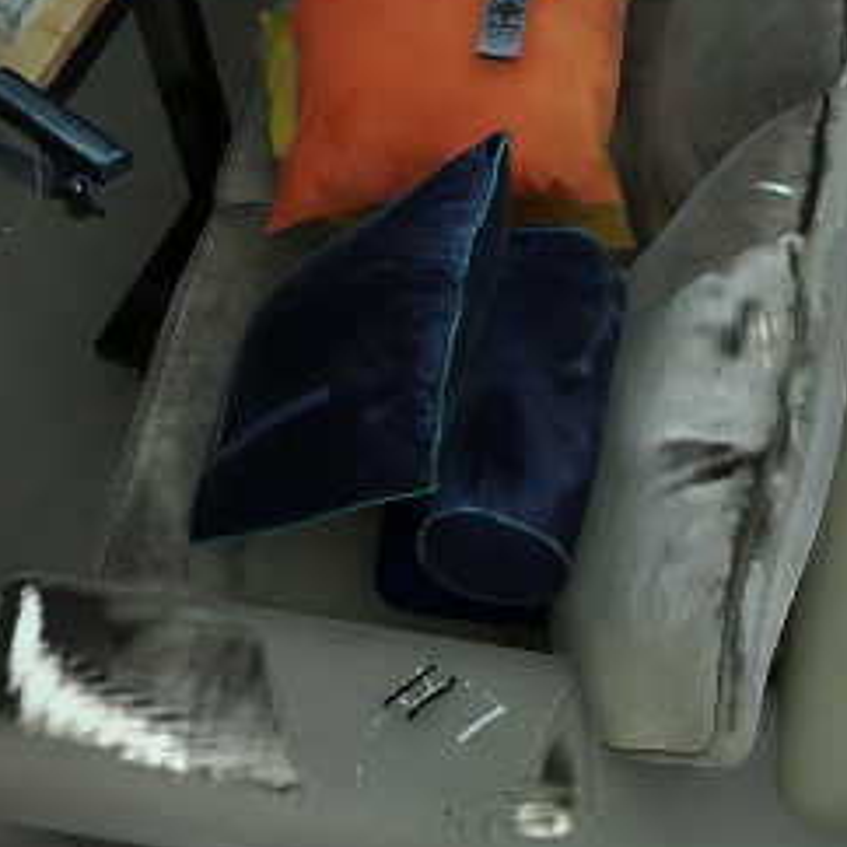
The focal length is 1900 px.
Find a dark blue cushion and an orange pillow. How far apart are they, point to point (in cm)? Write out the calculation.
Dark blue cushion: at (425, 554), depth ≈ 191.5 cm
Orange pillow: at (397, 99), depth ≈ 219.4 cm
Offset in the image plane ≈ 51.2 cm
Depth offset = 219.4 - 191.5 = 27.9 cm
Straight-line distance = √(offset in the image plane² + depth offset²) = √(51.2² + 27.9²) = 58.3 cm
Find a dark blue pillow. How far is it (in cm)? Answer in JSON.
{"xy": [365, 334], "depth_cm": 192.2}
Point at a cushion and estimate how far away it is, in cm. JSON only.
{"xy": [649, 582], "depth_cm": 173.8}
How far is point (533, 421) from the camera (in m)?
1.880
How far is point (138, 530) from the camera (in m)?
2.160
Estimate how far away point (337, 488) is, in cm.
192.6
